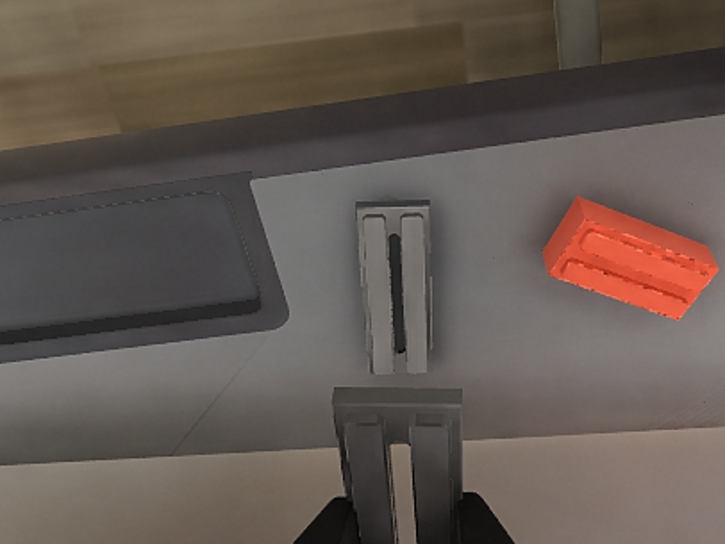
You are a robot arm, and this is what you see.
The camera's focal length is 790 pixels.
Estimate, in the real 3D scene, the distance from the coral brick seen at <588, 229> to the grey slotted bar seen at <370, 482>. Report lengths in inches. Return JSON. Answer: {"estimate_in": 3.3}
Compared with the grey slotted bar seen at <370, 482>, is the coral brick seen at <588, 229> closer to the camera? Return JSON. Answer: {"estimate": false}
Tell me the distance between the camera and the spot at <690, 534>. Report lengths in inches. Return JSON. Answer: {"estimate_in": 7.0}
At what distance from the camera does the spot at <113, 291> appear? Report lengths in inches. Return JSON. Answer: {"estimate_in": 7.7}
